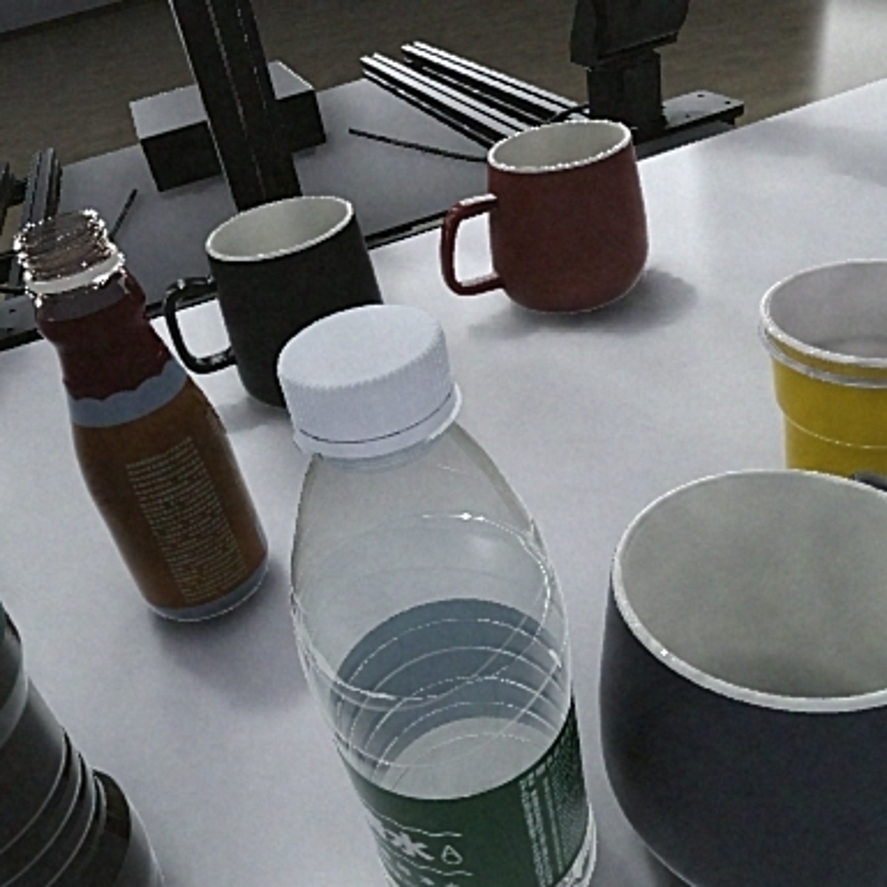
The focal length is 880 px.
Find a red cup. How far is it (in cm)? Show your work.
Pixel: (557, 234)
Endpoints: (444, 217), (646, 217)
Size in the image = 646 - 444 = 202 px
Physical size ≈ 11.4 cm
Distance = focal length * physical size / size in the image = 880 * 11.4 / 202 = 49.7 cm
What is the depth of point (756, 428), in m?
0.394
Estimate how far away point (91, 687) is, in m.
0.348
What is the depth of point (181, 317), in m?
0.630
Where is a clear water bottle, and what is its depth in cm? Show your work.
Pixel: (472, 724)
Endpoints: (293, 620), (558, 584)
Size in the image = sqrt((558 - 293)^2 + (620 - 584)^2) = 267 px
Physical size ≈ 5.6 cm
Distance = focal length * physical size / size in the image = 880 * 5.6 / 267 = 18.5 cm
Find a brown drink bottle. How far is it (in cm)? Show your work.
Pixel: (188, 472)
Endpoints: (37, 221), (230, 608)
Size in the image = sqrt((230 - 37)^2 + (608 - 221)^2) = 432 px
Physical size ≈ 16.5 cm
Distance = focal length * physical size / size in the image = 880 * 16.5 / 432 = 33.6 cm
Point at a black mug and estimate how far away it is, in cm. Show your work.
Pixel: (315, 273)
Endpoints: (201, 374), (352, 208)
Size in the image = sqrt((352 - 201)^2 + (374 - 208)^2) = 224 px
Physical size ≈ 12.5 cm
Distance = focal length * physical size / size in the image = 880 * 12.5 / 224 = 49.1 cm
